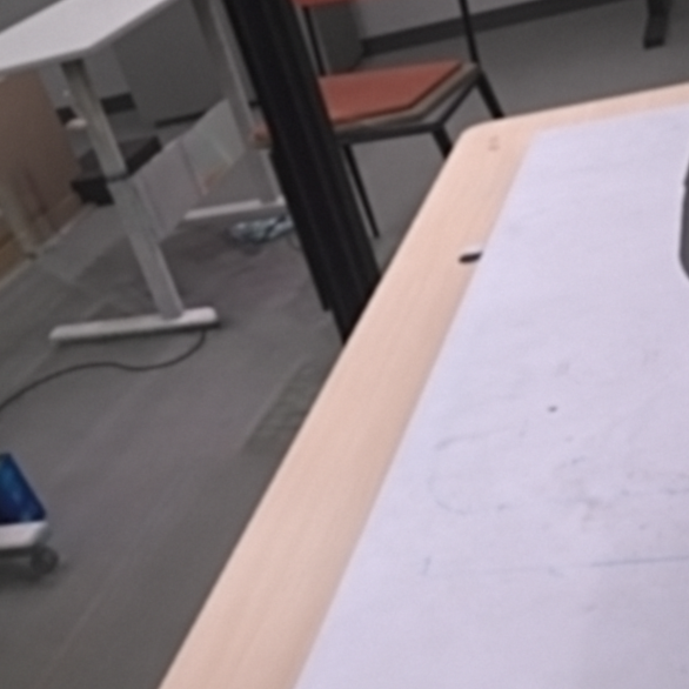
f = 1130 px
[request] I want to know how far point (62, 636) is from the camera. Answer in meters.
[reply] 1.93
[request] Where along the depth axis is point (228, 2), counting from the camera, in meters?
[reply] 2.01
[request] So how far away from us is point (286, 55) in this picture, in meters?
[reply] 2.03
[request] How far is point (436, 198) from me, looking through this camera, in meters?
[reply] 1.08
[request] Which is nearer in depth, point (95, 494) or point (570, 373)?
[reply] point (570, 373)
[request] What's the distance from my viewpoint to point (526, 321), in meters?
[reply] 0.77
